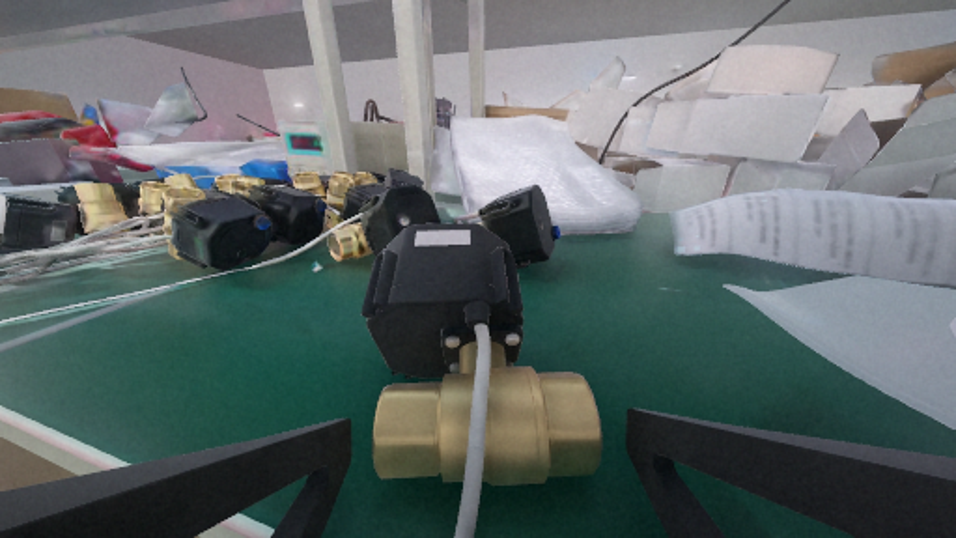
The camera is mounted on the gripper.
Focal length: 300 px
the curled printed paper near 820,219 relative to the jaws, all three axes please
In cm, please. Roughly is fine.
Right: 27 cm, up: 9 cm, forward: 15 cm.

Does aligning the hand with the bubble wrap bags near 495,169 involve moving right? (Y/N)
Y.

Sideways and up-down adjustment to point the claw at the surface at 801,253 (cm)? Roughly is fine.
Right: 25 cm, up: 6 cm.

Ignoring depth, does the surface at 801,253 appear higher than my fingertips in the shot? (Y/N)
Y.

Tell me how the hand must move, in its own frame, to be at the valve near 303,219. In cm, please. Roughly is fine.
Left: 20 cm, up: 10 cm, forward: 24 cm.

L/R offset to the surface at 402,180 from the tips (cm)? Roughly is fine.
Left: 11 cm.

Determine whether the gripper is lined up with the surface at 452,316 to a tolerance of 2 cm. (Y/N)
N.

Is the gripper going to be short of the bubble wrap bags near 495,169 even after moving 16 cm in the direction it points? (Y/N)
Y.

